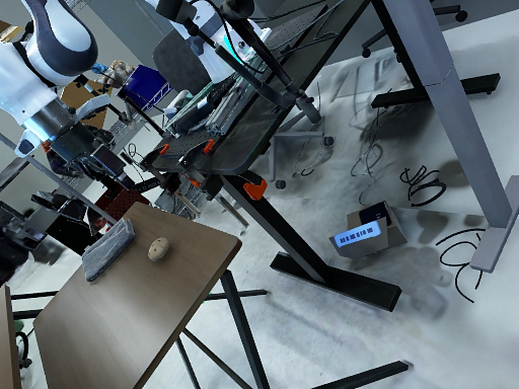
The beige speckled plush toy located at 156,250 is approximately 4.3 centimeters in width.
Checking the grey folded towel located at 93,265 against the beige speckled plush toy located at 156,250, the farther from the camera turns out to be the grey folded towel.
